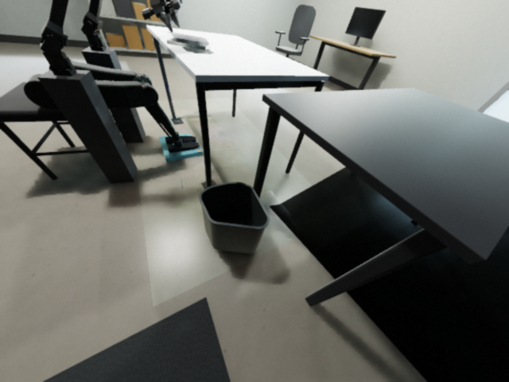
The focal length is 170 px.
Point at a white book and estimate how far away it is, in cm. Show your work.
Location: (190, 40)
Edge pixels: (171, 38), (209, 45)
Size in pixels = √((209 - 171)² + (45 - 38)²) = 39 px
True size ≈ 22.9 cm
Depth = focal length × true size / size in pixels = 170 × 22.9 / 39 = 99.8 cm
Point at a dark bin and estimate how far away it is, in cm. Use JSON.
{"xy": [238, 218], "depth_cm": 110.3}
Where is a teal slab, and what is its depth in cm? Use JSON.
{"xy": [184, 153], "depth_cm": 142.1}
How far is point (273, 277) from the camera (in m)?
0.896
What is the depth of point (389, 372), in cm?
70.8
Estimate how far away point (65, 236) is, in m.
0.887
